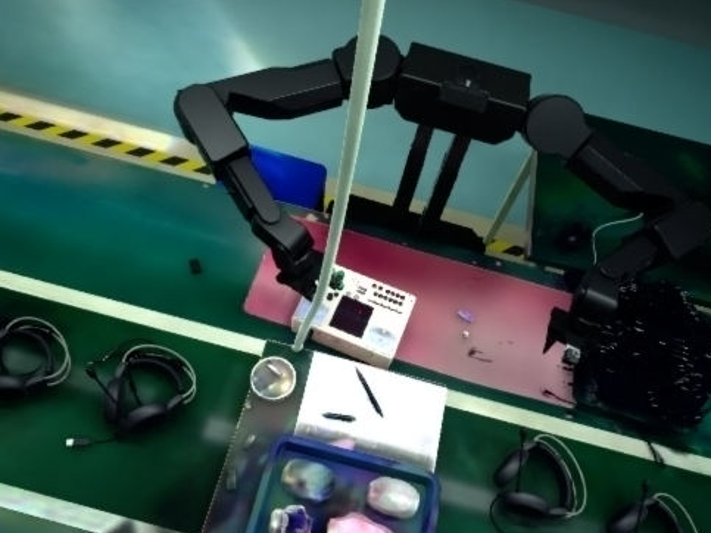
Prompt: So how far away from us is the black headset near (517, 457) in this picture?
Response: 1.21 meters

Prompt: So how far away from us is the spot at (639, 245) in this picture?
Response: 1.18 meters

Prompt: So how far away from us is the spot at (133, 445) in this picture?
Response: 1.20 meters

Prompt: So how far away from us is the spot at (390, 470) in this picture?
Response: 1.15 meters

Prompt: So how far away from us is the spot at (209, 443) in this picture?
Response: 1.22 meters

